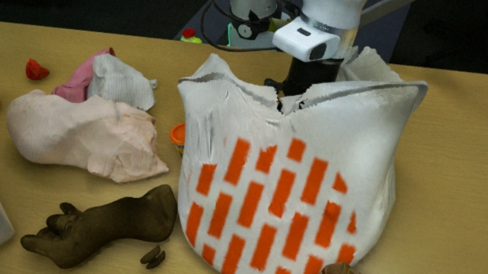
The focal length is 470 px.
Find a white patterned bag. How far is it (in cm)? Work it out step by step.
Position in the image: (280, 210)
Edge pixels: (181, 168), (394, 166)
Span in pixels = sqrt((394 - 181)^2 + (168 - 166)^2) = 213 px
Actual span ≈ 31.3 cm
Distance from the camera = focal length * actual span / span in pixels = 470 * 31.3 / 213 = 69.1 cm
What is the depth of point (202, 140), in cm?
69.4
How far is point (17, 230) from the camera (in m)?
0.77
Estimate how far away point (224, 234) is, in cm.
68.1
